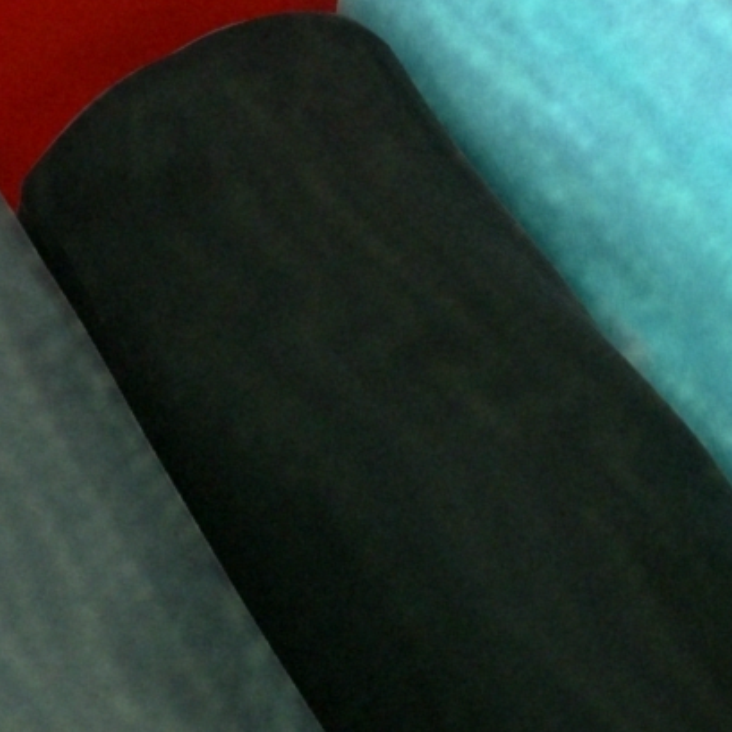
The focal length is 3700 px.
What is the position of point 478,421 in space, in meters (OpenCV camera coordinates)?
(0.018, 0.009, 0.604)

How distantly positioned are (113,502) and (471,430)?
0.195ft

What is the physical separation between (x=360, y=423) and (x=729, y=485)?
0.07 meters

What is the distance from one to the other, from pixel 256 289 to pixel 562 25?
82 millimetres

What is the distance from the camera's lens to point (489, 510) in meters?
0.59

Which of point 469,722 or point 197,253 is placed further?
point 197,253

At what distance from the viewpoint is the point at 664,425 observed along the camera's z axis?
2.030 ft

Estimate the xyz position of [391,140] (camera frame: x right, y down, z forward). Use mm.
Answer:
(4, -40, 655)

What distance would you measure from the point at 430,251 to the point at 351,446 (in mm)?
44

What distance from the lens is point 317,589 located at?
600 mm

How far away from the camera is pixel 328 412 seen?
1.997ft

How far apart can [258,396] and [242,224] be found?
36mm

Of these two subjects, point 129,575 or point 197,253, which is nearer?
point 129,575

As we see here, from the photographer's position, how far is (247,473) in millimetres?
614

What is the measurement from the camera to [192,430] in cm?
62.4

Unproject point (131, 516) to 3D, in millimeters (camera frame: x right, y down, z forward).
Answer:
(-38, 24, 602)

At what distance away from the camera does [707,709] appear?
572mm

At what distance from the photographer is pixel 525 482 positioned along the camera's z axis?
597 mm

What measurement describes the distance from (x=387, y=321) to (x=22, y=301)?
6.3 centimetres

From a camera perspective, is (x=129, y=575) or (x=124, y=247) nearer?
(x=129, y=575)

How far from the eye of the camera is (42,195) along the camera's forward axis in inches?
25.99
